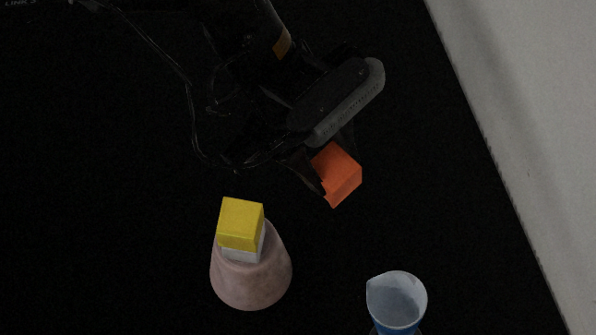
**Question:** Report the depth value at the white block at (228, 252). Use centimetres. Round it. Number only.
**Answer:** 185

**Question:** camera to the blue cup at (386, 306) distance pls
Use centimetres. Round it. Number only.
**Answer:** 187

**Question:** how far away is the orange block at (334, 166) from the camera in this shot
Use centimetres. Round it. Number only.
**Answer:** 177

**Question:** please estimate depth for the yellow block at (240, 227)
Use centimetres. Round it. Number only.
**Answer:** 181

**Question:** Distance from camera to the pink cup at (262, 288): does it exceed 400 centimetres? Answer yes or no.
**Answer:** no

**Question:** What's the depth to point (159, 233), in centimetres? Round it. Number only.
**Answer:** 197

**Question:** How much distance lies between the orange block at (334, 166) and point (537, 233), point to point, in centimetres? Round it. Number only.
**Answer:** 24

